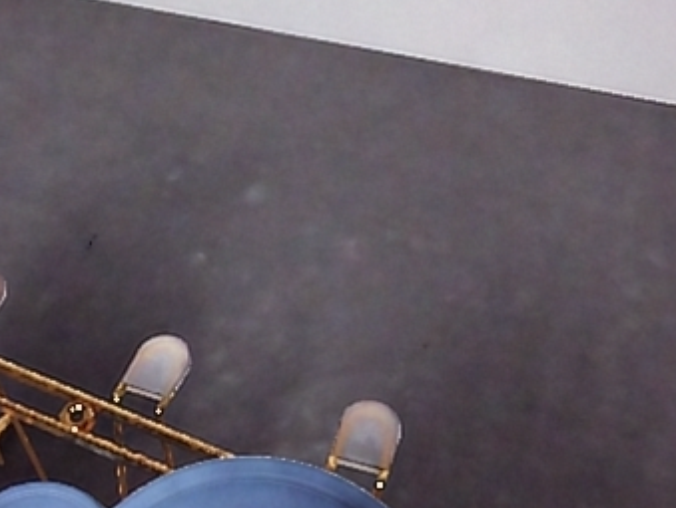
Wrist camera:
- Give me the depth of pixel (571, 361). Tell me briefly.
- Roughly 45.7 cm from the viewpoint.
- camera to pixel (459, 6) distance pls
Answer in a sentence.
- It's about 61.8 cm away.
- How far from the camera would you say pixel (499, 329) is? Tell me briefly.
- About 46.8 cm.
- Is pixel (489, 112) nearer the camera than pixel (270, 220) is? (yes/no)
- no
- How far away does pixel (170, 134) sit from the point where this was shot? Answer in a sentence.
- The camera is 56.4 cm from pixel (170, 134).
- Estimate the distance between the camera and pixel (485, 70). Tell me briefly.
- 64.1 cm, roughly.
